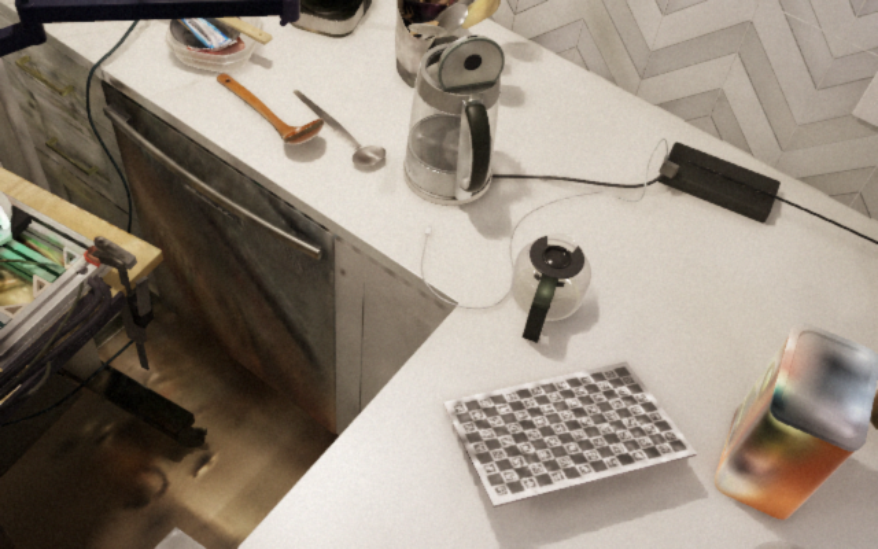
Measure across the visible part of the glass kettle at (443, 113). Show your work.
True size: about 14.0 cm
Edges: (411, 109), (497, 121)
Size in the image = sqrt((497 - 411)^2 + (121 - 109)^2) = 87 px
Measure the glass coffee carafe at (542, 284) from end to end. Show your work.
True size: about 13.1 cm
Edges: (518, 304), (584, 251)
Size in the image = sqrt((584 - 518)^2 + (304 - 251)^2) = 85 px
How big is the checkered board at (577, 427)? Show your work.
True size: about 29.6 cm
Edges: (467, 455), (661, 406)
Size in the image = sqrt((661 - 467)^2 + (455 - 406)^2) = 200 px
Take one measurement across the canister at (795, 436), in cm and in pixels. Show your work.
True size: about 26.6 cm
Edges: (761, 511), (841, 336)
Size in the image = sqrt((841 - 761)^2 + (511 - 336)^2) = 192 px
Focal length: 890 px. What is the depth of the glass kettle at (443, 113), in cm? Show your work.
Distance = focal length * true size / size in the image = 890 * 14.0 / 87 = 143.2 cm
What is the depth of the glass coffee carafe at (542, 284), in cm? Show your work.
Distance = focal length * true size / size in the image = 890 * 13.1 / 85 = 137.2 cm
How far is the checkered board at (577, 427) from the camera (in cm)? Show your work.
Distance = focal length * true size / size in the image = 890 * 29.6 / 200 = 131.7 cm
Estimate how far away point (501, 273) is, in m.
1.450
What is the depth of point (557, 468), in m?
1.180
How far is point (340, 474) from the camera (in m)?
1.213
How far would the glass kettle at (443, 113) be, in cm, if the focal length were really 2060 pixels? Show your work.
Distance = focal length * true size / size in the image = 2060 * 14.0 / 87 = 331.5 cm
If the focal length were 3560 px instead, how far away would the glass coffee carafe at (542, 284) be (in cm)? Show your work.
Distance = focal length * true size / size in the image = 3560 * 13.1 / 85 = 548.7 cm
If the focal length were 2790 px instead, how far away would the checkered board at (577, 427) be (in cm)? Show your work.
Distance = focal length * true size / size in the image = 2790 * 29.6 / 200 = 412.9 cm
